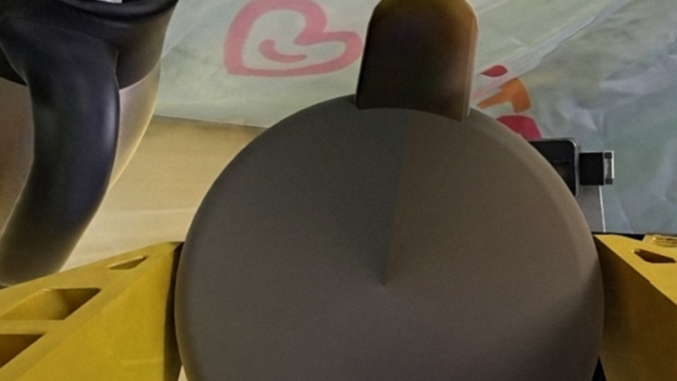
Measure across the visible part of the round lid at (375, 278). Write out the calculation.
True span ≈ 7.9 cm
Opposite edges: (186, 379), (562, 179)
Apparent span = √((562 − 186)² + (379 − 179)²) = 426 px
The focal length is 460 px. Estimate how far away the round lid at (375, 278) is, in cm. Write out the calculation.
Distance from the camera = focal length × true span / apparent span = 460 × 7.9 / 426 = 8.5 cm
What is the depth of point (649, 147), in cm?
56.9
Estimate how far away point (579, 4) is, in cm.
45.0
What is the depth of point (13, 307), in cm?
7.2
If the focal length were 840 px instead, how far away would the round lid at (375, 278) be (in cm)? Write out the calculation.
Distance from the camera = focal length × true span / apparent span = 840 × 7.9 / 426 = 15.6 cm
